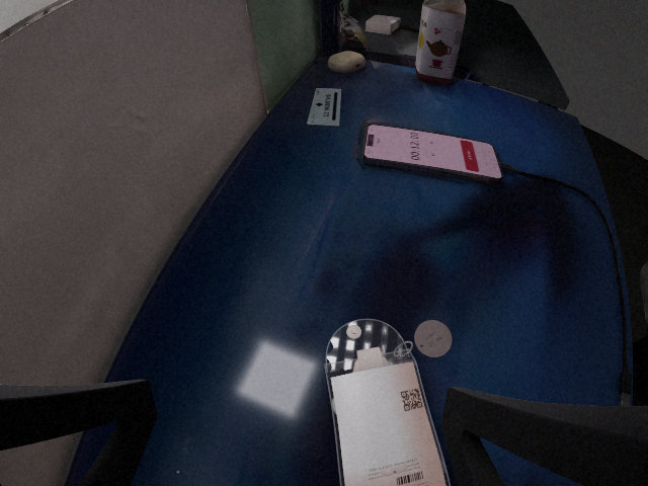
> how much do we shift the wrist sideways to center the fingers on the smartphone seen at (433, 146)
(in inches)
Looks like 5.2 inches to the right.
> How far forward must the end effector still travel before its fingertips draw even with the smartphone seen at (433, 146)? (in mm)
Approximately 269 millimeters.
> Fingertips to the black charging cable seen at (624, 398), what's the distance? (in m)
About 0.299 meters from the black charging cable seen at (624, 398).
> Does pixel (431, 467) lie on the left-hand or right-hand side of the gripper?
Hmm, right.
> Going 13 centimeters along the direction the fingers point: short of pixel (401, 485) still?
no
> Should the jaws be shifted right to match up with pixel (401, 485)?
yes
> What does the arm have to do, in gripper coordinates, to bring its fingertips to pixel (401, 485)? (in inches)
The TCP reaches pixel (401, 485) after a tool-frame translation of 2.2 inches to the right, 4.2 inches down and 2.5 inches forward.
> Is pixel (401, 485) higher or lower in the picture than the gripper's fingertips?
Pixel (401, 485) is lower in the picture.
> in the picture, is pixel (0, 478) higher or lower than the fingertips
Pixel (0, 478) is lower in the picture.
